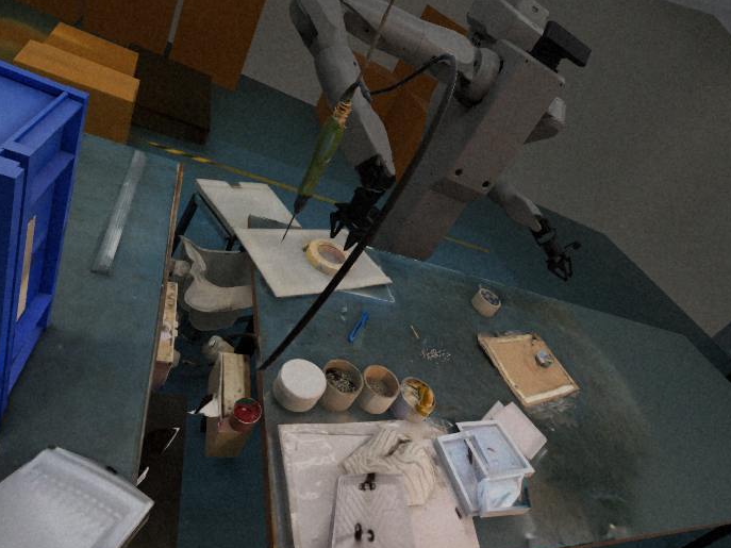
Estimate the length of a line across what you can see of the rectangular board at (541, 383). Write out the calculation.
Actual size: about 28.8 cm
Endpoints: (503, 334), (562, 411)
Size in the image = sqrt((562 - 503)^2 + (411 - 334)^2) = 97 px
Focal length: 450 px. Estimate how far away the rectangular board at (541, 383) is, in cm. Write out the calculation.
Distance = focal length * actual size / size in the image = 450 * 28.8 / 97 = 133.6 cm
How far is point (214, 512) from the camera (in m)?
1.352
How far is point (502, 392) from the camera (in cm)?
120.4
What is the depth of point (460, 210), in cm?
161.9
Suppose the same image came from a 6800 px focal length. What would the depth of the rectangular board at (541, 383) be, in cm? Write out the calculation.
Distance = focal length * actual size / size in the image = 6800 * 28.8 / 97 = 2019.0 cm
